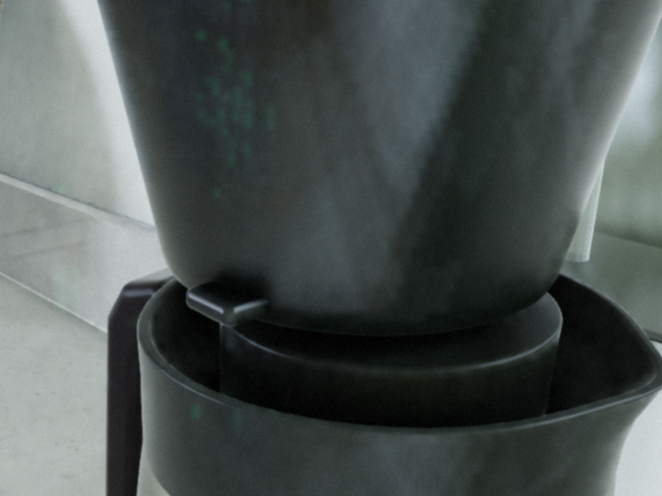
| 3D dist the surface at (x=408, y=152) to the surface at (x=564, y=205) | 4.4 cm |
| the surface at (x=16, y=112) depth from viewpoint | 74.5 cm |
| estimated 3D distance, the surface at (x=75, y=453) to the surface at (x=16, y=112) | 39.5 cm |
